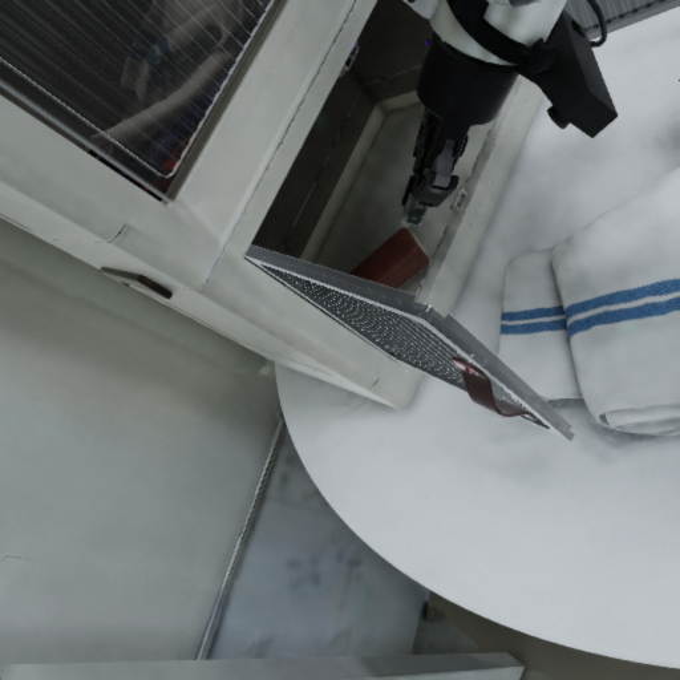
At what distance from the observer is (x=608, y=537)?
33.4 centimetres

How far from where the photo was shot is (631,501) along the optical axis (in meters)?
0.34

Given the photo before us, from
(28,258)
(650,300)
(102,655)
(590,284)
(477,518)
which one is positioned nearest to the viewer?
(650,300)

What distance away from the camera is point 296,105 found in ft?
1.15

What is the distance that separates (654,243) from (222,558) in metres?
0.76

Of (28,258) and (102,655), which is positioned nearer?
(28,258)

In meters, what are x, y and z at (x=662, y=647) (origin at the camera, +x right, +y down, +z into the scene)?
(0.204, 0.194, 0.292)

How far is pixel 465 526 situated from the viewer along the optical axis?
15.98 inches

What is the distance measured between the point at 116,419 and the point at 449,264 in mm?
502

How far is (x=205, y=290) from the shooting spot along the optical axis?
0.33 metres

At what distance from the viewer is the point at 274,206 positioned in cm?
67.4

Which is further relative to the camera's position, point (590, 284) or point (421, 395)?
point (421, 395)

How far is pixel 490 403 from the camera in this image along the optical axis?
0.26 m

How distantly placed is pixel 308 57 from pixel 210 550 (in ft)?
2.39

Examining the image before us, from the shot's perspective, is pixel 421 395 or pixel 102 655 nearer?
pixel 421 395

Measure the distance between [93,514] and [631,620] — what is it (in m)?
0.64

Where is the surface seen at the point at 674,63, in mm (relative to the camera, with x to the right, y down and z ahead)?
(336, -279, 465)

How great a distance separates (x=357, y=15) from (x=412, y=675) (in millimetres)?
814

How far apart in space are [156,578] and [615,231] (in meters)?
0.76

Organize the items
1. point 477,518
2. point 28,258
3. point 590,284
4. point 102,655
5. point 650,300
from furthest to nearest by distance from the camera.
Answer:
1. point 102,655
2. point 28,258
3. point 477,518
4. point 590,284
5. point 650,300

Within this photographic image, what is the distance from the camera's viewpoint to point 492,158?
0.52 m

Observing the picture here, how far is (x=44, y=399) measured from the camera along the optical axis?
1.949 feet

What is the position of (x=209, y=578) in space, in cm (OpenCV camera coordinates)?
(-21.9, 39.8, 77.1)
